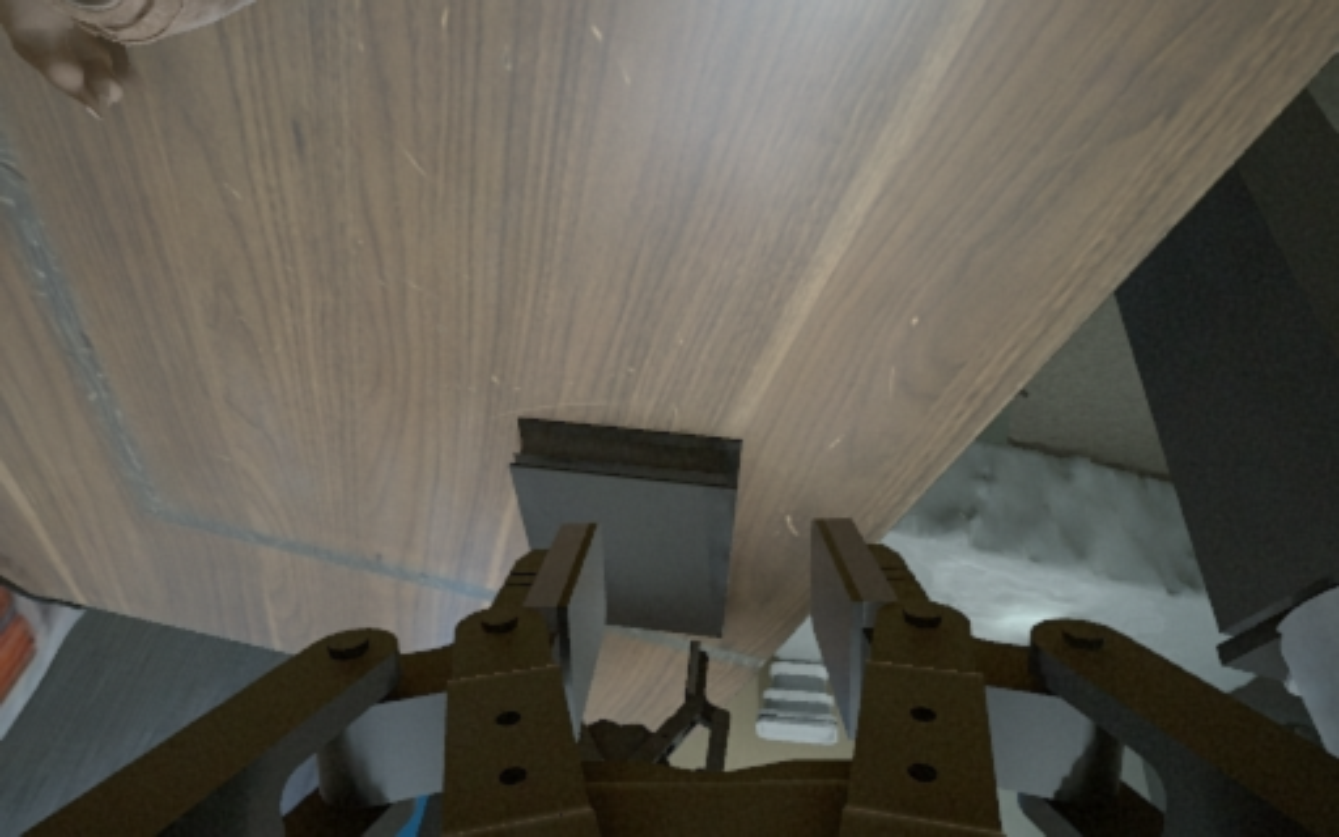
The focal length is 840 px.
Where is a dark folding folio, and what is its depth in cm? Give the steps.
Position in the image: (670, 584)
Opposite edges: (521, 517), (731, 538)
Apparent size = √((731 − 521)² + (538 − 517)²) = 211 px
True size ≈ 12.2 cm
Distance from the camera = focal length × true size / apparent size = 840 × 12.2 / 211 = 48.6 cm
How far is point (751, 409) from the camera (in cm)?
42.6
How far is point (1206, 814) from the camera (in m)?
0.081
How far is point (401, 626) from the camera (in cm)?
69.0
